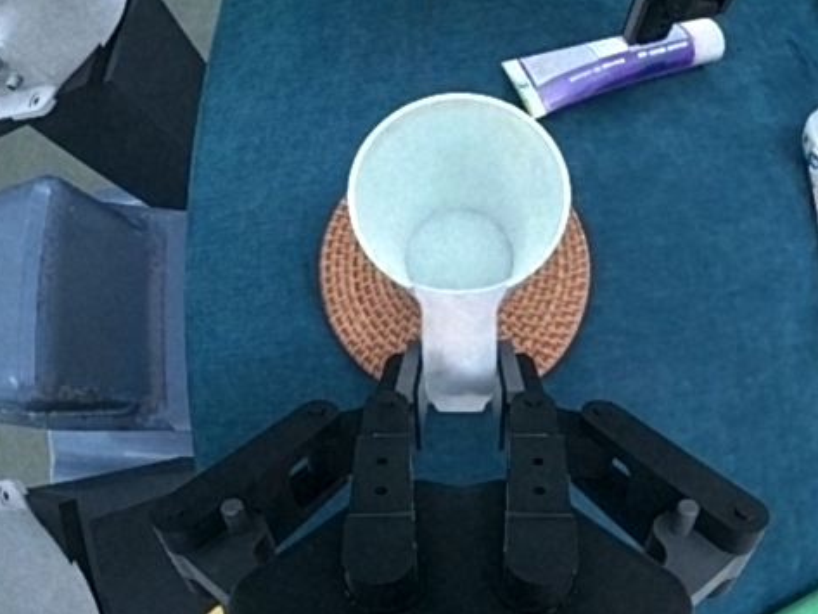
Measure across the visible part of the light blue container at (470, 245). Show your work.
True size ≈ 6.6 cm
Opposite edges: (394, 280), (570, 201)
Apparent size = √((570 − 394)² + (280 − 201)²) = 193 px
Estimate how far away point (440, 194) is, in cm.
24.2
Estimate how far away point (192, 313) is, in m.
0.258
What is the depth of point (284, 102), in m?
0.293
